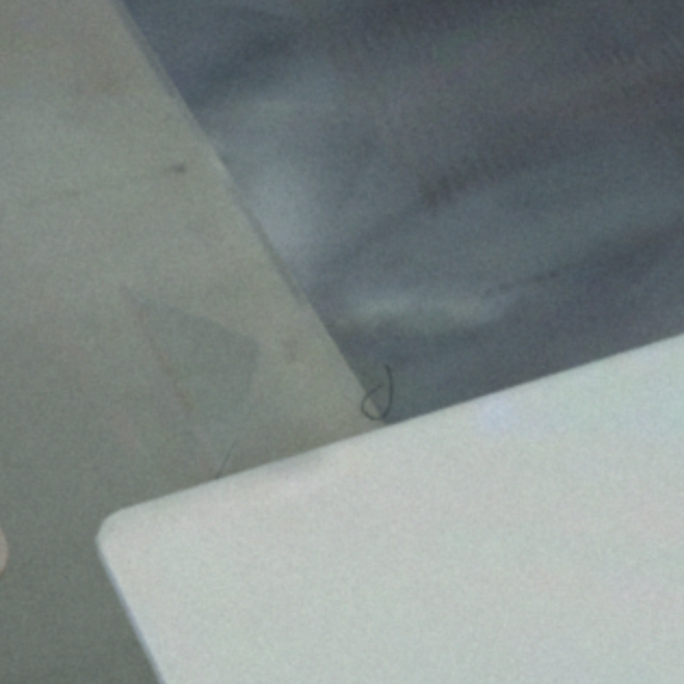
When point (x=356, y=371) and point (x=600, y=609) are compared by distance to the camera, the closer is point (x=600, y=609).
Seen from the camera, point (x=7, y=349) lies at a depth of 3.56 m.
Point (x=553, y=418) is at a depth of 2.63 m.
A straight line from point (x=7, y=241) to point (x=345, y=464) would be 1.46 m long.
From where the picture was taken, point (x=356, y=366) is about 3.77 m away.
The z-distance from the camera to point (x=7, y=241) is 3.72 m.
From the lens, point (x=345, y=464) is about 2.49 m away.
